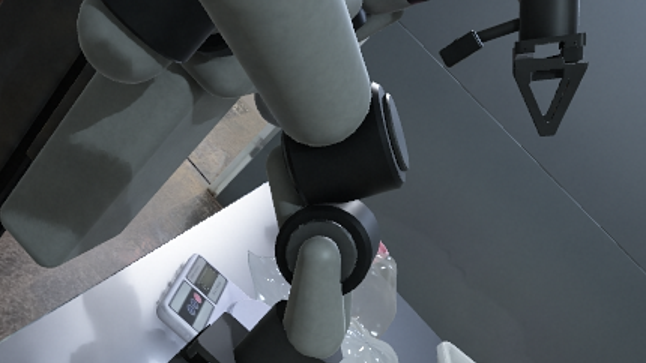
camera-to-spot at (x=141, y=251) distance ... 2.358m
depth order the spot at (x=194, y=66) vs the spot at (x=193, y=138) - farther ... the spot at (x=193, y=138)
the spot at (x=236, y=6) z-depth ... 0.306m
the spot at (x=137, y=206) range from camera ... 0.759m
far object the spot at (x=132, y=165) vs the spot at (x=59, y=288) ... the spot at (x=59, y=288)
